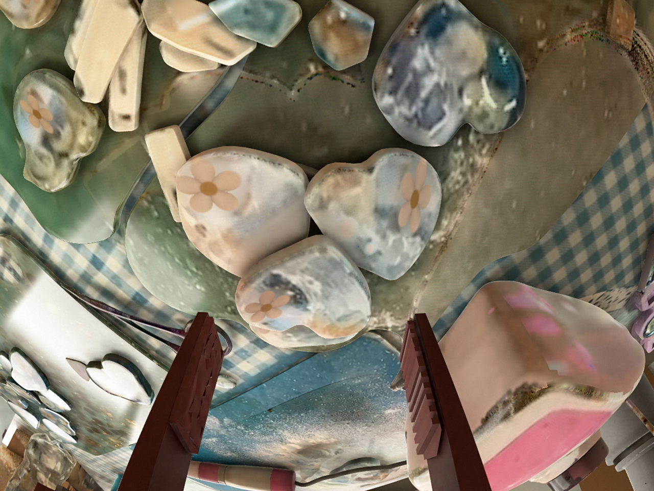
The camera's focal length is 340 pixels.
**Question:** What distance separates the heart near column 287, row 276 from the camera?
**Answer:** Approx. 112 mm

**Question:** I want to know how far the narrow beige bar near column 129, row 78 is from the camera.
**Answer:** Approx. 92 mm

**Question:** How far does the point at column 622, row 10 lie from the point of view of this shot?
**Answer:** Approx. 71 mm

**Question:** am i right that the point at column 447, row 106 is further from camera than the point at column 68, row 394
Answer yes or no.
**Answer:** No

**Question:** How much distance separates the camera from the point at column 57, row 219?
**Answer:** Approx. 124 mm

**Question:** Estimate depth: the point at column 79, row 112.
**Answer:** Approx. 95 mm

**Question:** what is distance of the point at column 598, row 193 to the camera
**Answer:** Approx. 124 mm

**Question:** I need the actual distance from the narrow beige bar near column 129, row 78 to the heart near column 287, row 276, not the on-screen one.
**Answer:** Approx. 89 mm

